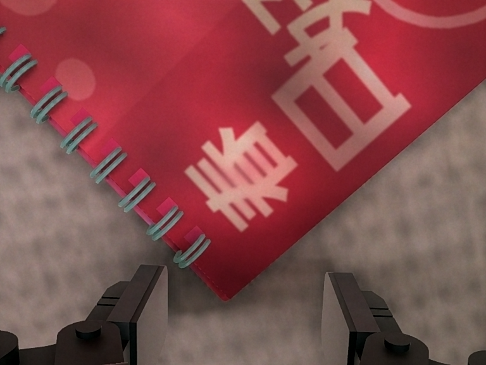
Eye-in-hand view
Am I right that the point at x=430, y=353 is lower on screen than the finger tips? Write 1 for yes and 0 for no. 1
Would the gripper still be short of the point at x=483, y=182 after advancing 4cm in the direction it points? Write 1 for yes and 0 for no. 0
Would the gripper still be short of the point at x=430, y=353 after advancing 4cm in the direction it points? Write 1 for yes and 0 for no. 0
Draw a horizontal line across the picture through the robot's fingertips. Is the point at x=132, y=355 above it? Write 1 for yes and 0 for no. 0
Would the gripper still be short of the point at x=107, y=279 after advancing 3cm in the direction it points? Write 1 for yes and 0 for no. 0
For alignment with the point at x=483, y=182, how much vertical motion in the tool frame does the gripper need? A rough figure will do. up: 3cm
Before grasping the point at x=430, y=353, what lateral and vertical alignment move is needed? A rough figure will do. right: 6cm; down: 2cm
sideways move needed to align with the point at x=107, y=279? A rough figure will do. left: 4cm
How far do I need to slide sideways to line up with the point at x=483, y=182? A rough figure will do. right: 7cm
